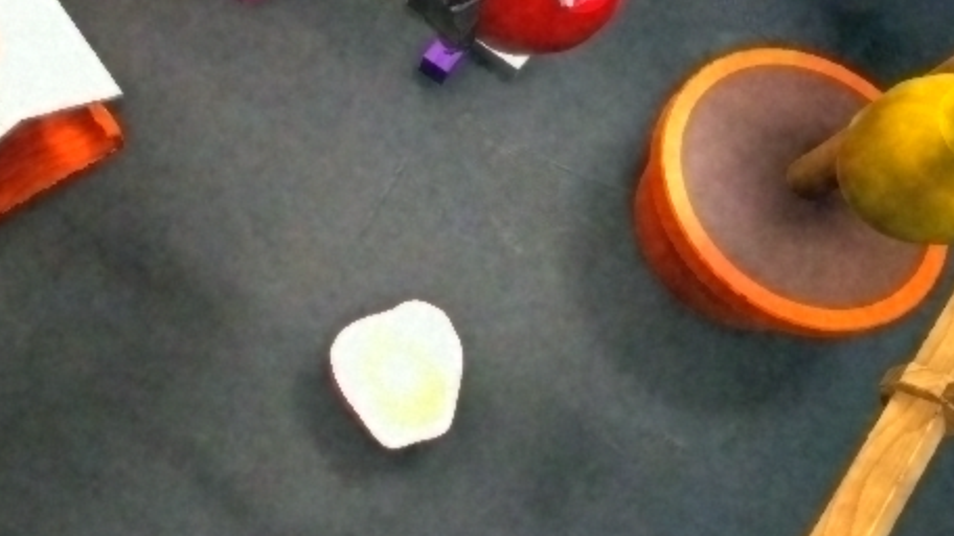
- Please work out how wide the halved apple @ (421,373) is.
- 51 millimetres
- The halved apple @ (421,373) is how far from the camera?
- 358 millimetres
